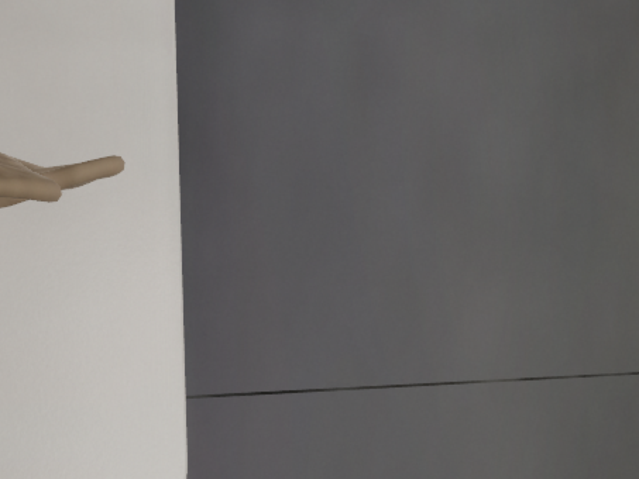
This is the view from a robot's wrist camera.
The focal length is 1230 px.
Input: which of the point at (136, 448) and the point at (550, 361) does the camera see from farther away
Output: the point at (550, 361)
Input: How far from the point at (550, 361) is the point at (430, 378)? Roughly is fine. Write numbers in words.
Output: twenty-five centimetres
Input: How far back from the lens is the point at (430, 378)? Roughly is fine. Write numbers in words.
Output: one hundred eighty-one centimetres
